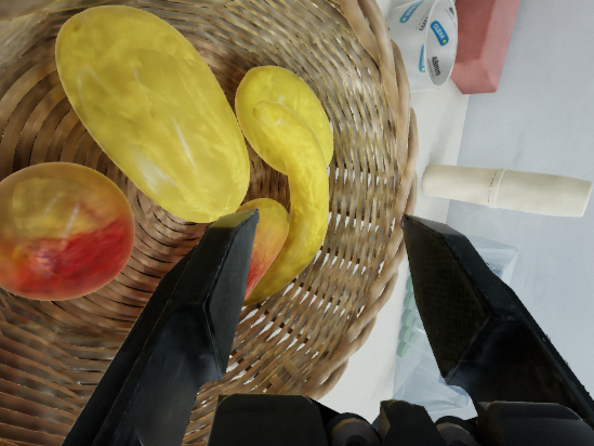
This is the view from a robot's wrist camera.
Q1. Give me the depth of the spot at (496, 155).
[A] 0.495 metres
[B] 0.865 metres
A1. A

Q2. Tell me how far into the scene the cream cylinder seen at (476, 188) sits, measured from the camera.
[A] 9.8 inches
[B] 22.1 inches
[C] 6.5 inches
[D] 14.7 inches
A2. D

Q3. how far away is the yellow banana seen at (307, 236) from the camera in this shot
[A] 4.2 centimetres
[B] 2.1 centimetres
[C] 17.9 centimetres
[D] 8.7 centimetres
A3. C

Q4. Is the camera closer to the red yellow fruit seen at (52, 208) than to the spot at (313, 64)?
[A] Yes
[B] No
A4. A

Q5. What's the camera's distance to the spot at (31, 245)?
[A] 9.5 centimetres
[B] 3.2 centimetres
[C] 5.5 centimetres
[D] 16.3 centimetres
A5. A

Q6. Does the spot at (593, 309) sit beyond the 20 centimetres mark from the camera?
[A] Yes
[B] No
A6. A

